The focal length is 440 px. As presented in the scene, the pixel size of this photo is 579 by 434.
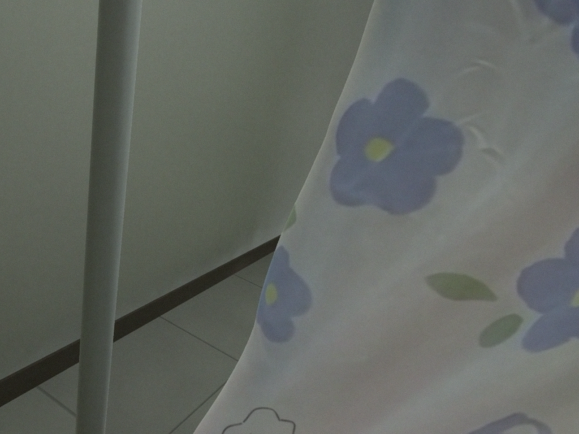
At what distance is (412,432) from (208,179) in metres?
1.73

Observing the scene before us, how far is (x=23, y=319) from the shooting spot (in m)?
1.42

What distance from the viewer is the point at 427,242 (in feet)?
1.30

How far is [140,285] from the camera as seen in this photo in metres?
1.88

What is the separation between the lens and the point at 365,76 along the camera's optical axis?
1.287ft

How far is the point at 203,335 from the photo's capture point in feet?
6.56

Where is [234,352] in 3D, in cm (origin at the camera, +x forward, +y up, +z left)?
(194.1, -59.4, 23.9)

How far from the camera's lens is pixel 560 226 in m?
0.34

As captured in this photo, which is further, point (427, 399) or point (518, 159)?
point (427, 399)

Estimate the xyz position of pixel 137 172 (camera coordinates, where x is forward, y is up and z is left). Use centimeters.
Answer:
(163.5, 16.4, 56.3)

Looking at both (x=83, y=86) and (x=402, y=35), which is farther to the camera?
(x=83, y=86)

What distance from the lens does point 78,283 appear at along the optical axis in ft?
5.17

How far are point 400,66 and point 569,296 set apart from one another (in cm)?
23.1

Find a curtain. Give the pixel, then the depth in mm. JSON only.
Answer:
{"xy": [207, 420], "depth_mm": 557}

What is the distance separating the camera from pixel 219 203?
2.20 m

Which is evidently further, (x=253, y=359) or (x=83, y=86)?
(x=83, y=86)

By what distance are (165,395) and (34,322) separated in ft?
1.72

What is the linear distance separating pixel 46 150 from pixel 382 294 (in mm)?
1205
